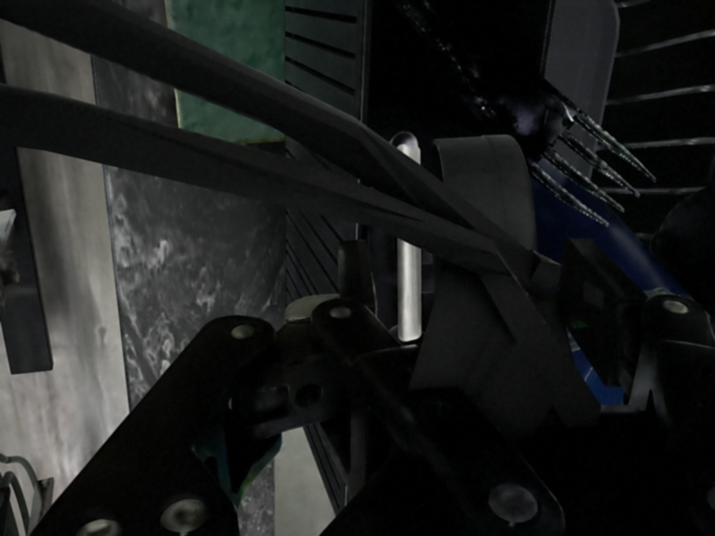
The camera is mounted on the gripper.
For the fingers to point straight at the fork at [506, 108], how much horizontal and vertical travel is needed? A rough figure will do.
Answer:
right: 2cm; up: 3cm
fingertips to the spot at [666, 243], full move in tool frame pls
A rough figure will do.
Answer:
right: 10cm; down: 3cm; forward: 8cm
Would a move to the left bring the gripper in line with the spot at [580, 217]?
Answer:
no
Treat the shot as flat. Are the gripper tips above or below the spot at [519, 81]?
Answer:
below
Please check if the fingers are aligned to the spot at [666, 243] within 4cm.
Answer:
no
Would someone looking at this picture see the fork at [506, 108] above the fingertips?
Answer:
yes
